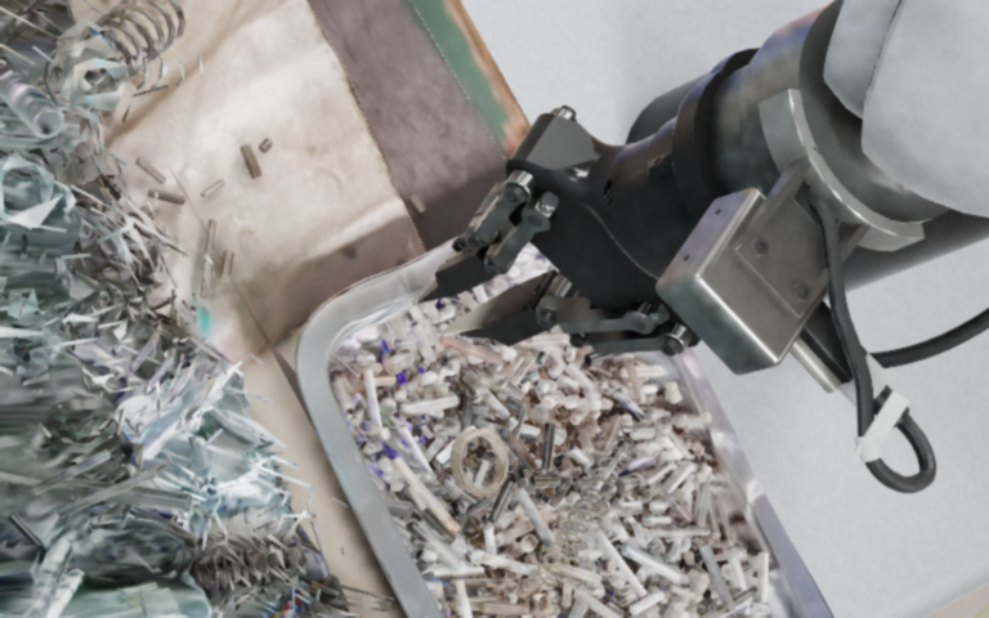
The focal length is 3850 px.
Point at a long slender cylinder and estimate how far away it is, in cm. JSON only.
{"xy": [438, 513], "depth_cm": 140.5}
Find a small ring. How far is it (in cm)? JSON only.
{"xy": [493, 437], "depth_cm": 142.1}
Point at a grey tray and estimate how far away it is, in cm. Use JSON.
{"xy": [401, 571], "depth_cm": 138.6}
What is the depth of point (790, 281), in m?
1.172
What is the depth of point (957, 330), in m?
1.239
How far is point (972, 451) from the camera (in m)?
2.042
